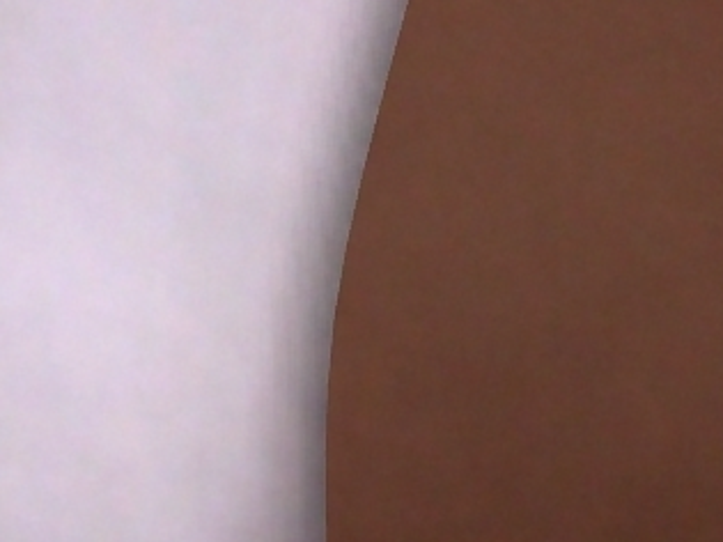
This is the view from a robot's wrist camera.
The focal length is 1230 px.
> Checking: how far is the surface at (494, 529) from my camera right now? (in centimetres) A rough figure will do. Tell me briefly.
I'd say 10 cm.
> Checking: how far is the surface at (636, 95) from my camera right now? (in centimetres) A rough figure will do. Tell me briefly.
I'd say 9 cm.
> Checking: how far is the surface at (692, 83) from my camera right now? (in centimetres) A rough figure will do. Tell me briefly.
I'd say 9 cm.
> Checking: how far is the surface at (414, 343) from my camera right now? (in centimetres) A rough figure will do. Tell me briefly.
I'd say 10 cm.
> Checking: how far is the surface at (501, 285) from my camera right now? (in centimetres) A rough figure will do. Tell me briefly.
I'd say 9 cm.
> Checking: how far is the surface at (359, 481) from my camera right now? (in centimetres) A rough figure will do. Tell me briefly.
I'd say 10 cm.
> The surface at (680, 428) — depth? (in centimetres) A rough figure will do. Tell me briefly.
It's roughly 10 cm from the lens.
